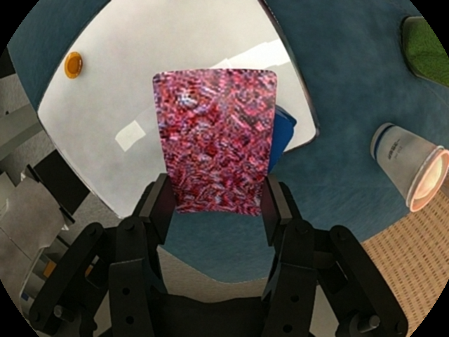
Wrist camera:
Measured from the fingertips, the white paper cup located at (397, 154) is 182 millimetres away.
